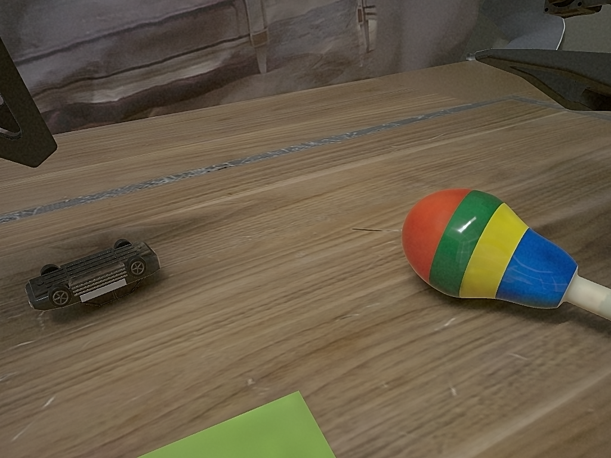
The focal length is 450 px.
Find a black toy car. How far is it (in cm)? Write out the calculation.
Location: (107, 273)
Edges: (85, 256), (102, 305)
Span in the image = sqrt((102 - 85)^2 + (305 - 256)^2) = 52 px
Actual span ≈ 3.2 cm
Depth = focal length * actual span / span in the image = 450 * 3.2 / 52 = 27.7 cm
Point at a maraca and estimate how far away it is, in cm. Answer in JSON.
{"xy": [435, 241], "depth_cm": 23.1}
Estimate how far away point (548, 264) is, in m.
0.22
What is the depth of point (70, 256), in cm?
32.6
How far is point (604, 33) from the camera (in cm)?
73.0
